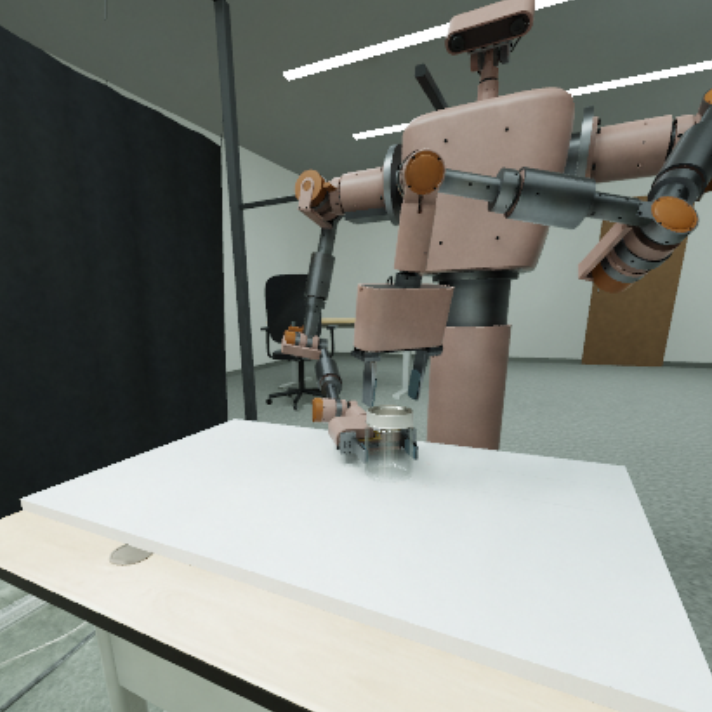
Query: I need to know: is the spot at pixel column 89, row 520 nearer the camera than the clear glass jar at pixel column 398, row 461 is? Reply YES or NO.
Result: YES
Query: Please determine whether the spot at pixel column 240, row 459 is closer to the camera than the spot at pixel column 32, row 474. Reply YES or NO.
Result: YES
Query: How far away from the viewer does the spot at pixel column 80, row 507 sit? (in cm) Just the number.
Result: 53.3
